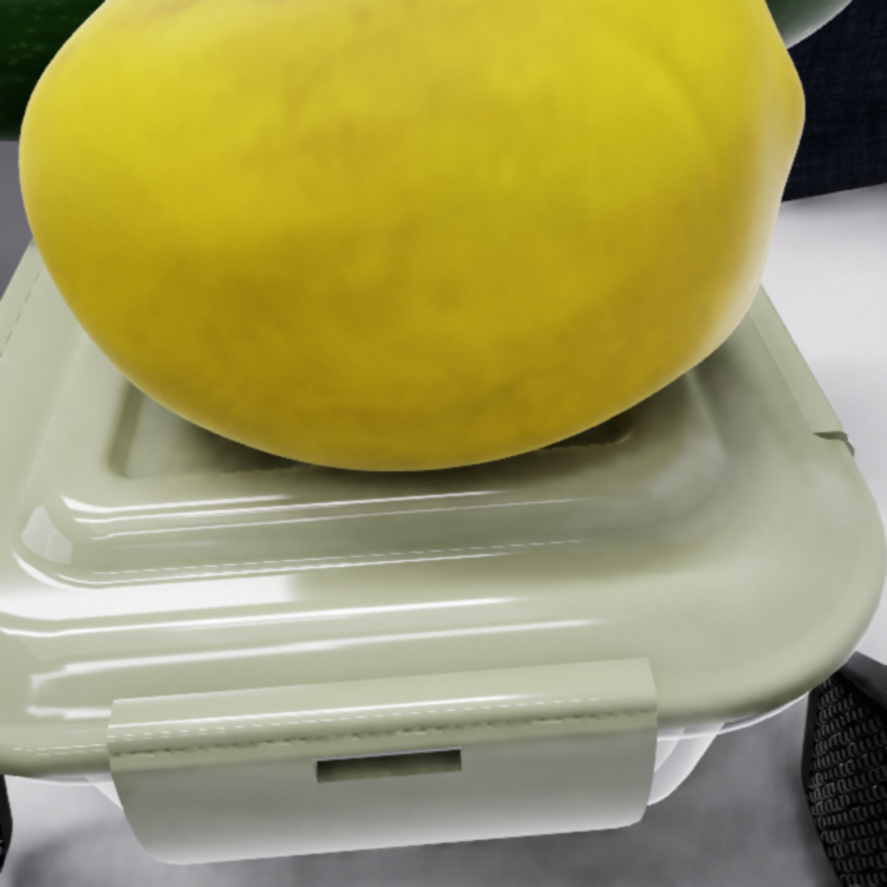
What lateral and vertical jog brings the TCP onto the line toward point column 886, row 146?
A: left 128 mm and up 79 mm
B: right 128 mm and up 79 mm
C: left 128 mm and down 79 mm
D: right 128 mm and down 79 mm
B
From the jaws, how far left or right is point column 35, row 286?
A: right 50 mm
B: left 50 mm
B
To line the hand up with point column 808, row 154, how far left or right, and how far up or down?
A: right 106 mm and down 76 mm
B: left 106 mm and up 76 mm
C: right 106 mm and up 76 mm
D: left 106 mm and down 76 mm
C
Before grasping, in my camera's picture, do I need to go up or down to point straight at point column 35, row 286?
A: down
B: up
B
